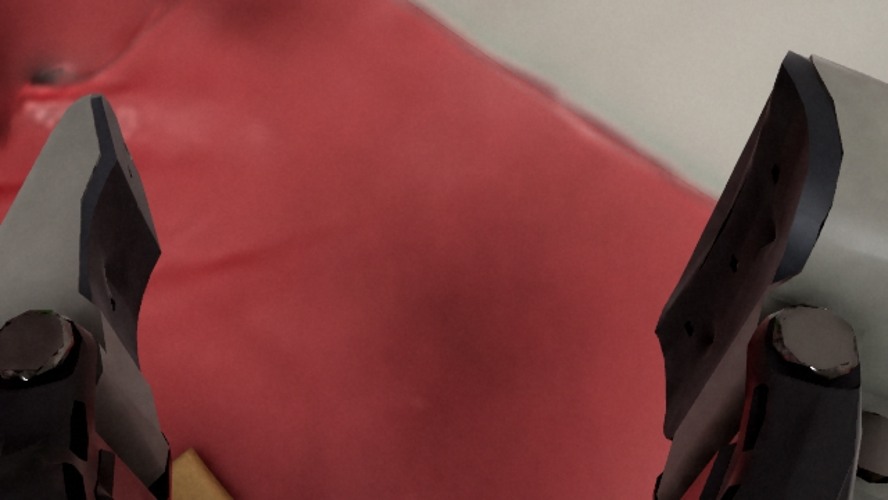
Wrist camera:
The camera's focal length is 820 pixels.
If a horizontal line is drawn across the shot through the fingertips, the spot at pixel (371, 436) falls below it.
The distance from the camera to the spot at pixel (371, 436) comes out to 34 centimetres.
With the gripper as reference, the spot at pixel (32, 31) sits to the left.
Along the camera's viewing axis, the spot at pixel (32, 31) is 40 centimetres out.
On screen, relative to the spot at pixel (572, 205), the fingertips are higher.
